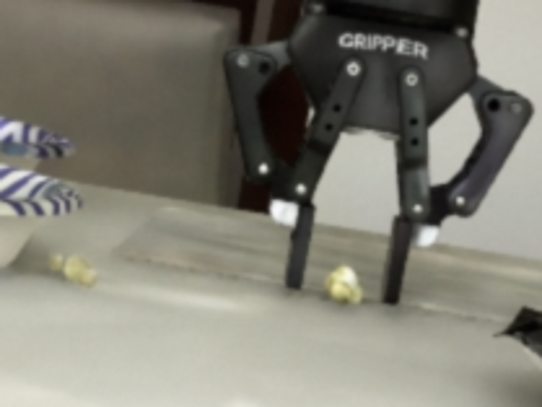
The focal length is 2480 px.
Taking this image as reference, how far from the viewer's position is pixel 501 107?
42.34 inches

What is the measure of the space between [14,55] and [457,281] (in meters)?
0.712

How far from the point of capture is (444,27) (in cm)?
107.1

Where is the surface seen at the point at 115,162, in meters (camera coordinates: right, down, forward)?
(-0.117, -0.031, 1.863)

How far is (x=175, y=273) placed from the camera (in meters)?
1.100

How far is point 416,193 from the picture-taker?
107.8 cm

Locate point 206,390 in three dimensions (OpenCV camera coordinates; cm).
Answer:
(-2.2, 6.4, 85.0)

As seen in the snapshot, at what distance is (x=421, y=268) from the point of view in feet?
4.071

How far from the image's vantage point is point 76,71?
1.863 meters

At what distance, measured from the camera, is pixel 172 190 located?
1870 millimetres

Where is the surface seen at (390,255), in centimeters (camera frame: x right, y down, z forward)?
(5.3, 2.3, 109.0)

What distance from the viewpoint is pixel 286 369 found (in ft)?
3.002

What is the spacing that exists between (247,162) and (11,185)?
102 millimetres

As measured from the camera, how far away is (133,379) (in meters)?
0.847
